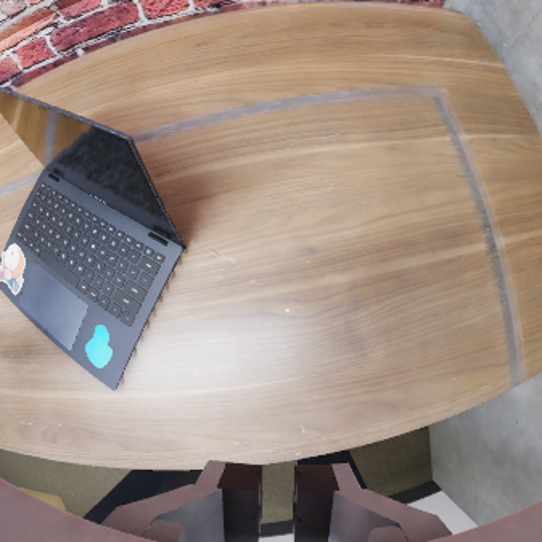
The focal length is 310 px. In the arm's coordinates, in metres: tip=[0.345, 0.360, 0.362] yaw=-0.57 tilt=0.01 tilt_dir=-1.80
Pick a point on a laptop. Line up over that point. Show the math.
Laptop: pixel (127, 250)
Going straight down, the gripper lands at: (281, 351)
Offset right in the image ~ -0.201 m
Offset up in the image ~ 0.115 m
Image right, in the arm's axes = (cos(yaw), sin(yaw)) = (cos(-0.57), sin(-0.57)) = (0.842, -0.540)
Image up, in the arm's axes = (-sin(yaw), cos(yaw)) = (0.540, 0.842)
Move = offset right * image right + offset up * image up = -0.201 * (0.842, -0.540) + 0.115 * (0.540, 0.842) = (-0.107, 0.205) m
Goal = tip + move = (0.345, 0.360) + (-0.107, 0.205) = (0.238, 0.565) m
Distance to move = sqrt((-0.107)**2 + 0.205**2) = 0.231 m
Lined up before moving (within 0.02 m)? 0.231 >= 0.02, so no
